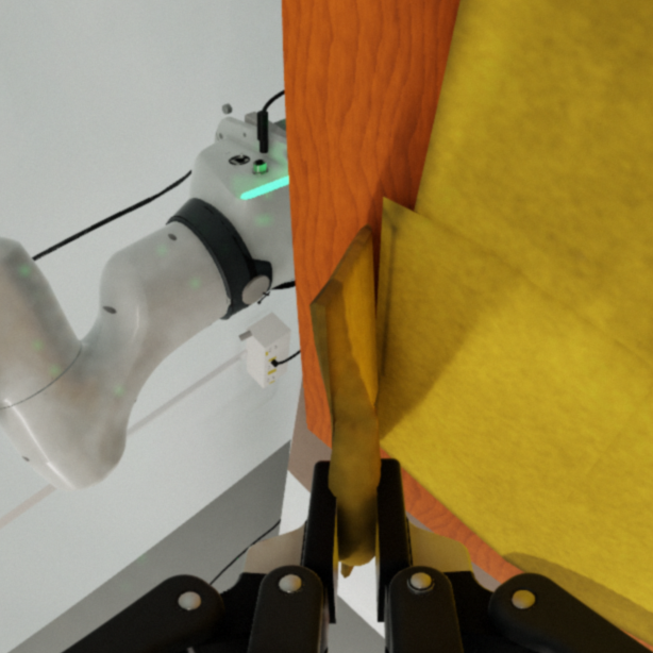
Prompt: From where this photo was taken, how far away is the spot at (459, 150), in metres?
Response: 0.115

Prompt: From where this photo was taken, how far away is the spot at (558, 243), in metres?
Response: 0.108

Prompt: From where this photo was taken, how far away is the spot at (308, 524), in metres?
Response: 0.108

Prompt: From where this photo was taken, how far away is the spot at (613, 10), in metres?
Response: 0.071

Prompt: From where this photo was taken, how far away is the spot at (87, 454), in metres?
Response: 0.424

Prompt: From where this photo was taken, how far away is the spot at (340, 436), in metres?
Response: 0.121

